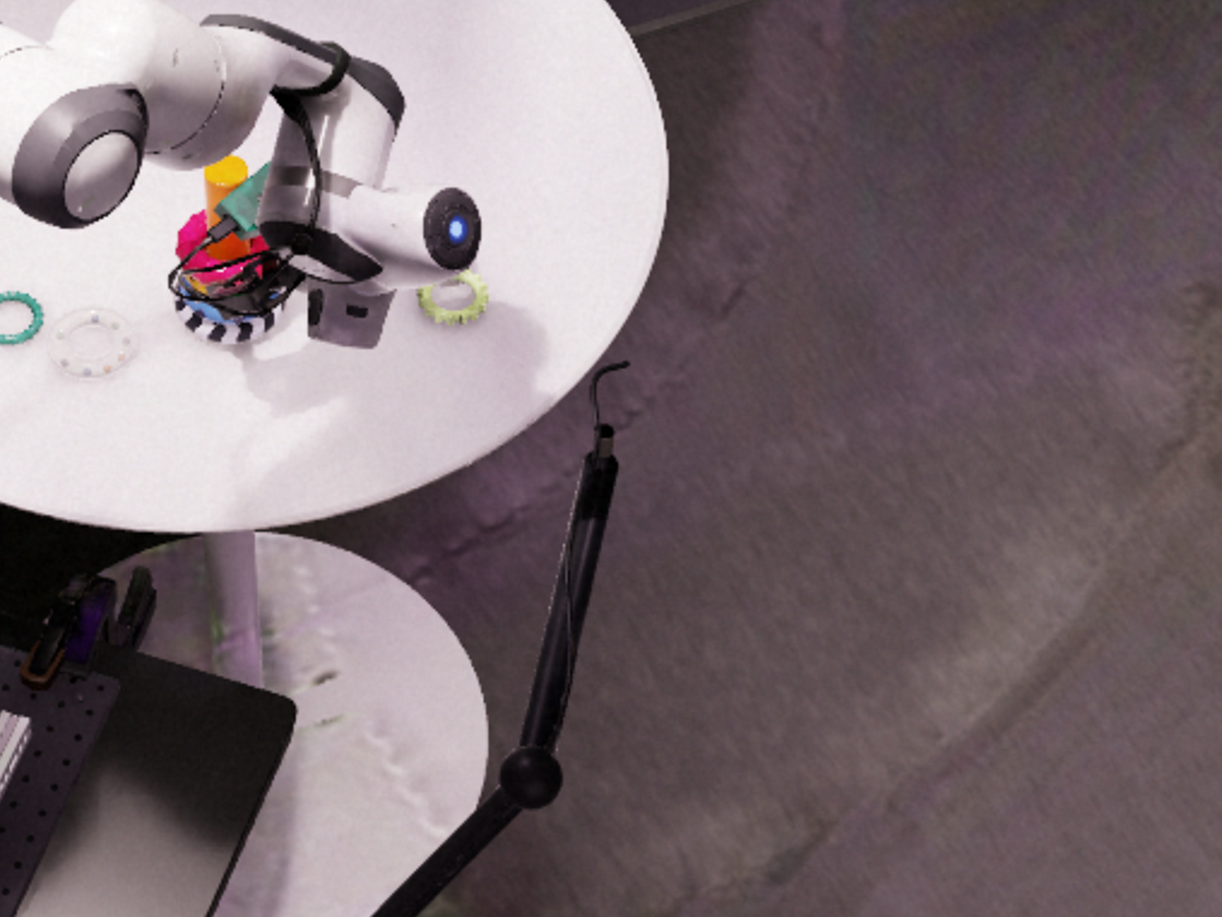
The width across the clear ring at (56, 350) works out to 0.08 m.
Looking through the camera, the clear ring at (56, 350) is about 2.99 m away.
